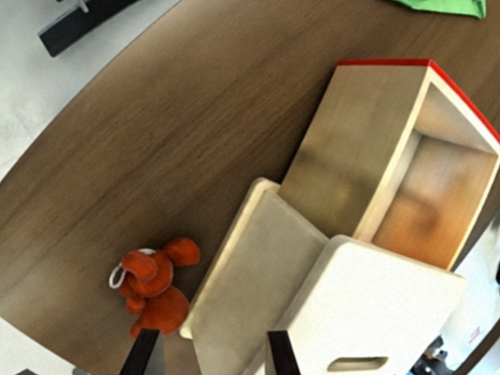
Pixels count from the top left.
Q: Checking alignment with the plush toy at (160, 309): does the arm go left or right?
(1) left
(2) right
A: (1)
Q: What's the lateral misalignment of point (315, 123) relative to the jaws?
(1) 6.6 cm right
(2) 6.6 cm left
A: (1)
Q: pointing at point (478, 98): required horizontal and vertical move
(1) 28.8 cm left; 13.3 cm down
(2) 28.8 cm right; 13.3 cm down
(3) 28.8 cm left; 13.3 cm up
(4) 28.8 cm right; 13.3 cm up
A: (4)
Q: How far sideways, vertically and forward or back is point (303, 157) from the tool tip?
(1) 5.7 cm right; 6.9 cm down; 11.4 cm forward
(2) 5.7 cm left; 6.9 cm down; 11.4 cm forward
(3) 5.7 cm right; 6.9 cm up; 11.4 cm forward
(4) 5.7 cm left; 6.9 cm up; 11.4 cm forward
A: (3)
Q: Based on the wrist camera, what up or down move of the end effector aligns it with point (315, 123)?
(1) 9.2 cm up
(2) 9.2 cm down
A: (1)
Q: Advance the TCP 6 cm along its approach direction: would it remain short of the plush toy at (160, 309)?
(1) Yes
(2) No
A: (1)
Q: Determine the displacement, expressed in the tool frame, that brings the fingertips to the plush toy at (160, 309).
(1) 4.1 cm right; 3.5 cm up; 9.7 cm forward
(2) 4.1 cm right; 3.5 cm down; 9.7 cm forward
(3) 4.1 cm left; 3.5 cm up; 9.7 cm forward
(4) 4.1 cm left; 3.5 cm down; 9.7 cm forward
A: (4)
